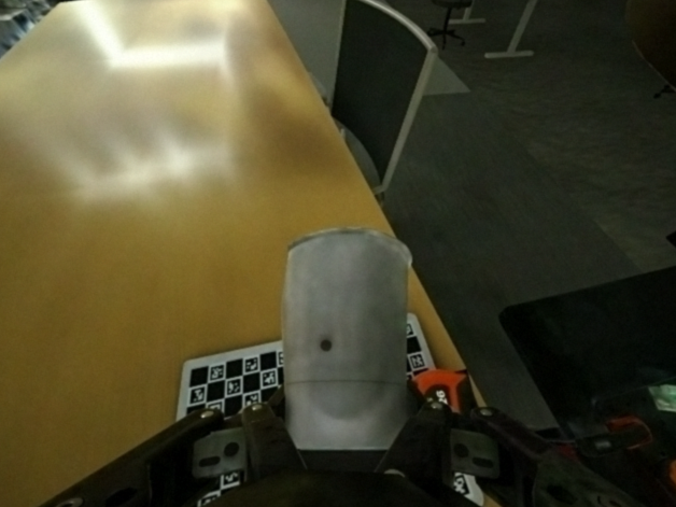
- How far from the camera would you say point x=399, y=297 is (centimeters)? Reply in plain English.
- Point x=399, y=297 lies at roughly 14.4 cm from the camera.
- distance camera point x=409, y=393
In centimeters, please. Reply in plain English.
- Point x=409, y=393 sits 13.0 cm from the camera.
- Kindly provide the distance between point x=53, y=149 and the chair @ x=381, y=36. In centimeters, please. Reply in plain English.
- The real-world distance between point x=53, y=149 and the chair @ x=381, y=36 is approximately 82.3 cm.
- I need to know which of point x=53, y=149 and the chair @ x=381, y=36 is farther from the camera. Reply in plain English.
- Checking point x=53, y=149 against the chair @ x=381, y=36, the farther from the camera turns out to be the chair @ x=381, y=36.
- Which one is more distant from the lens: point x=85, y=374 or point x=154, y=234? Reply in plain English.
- Given point x=85, y=374 and point x=154, y=234, the farther one from the lens is point x=154, y=234.
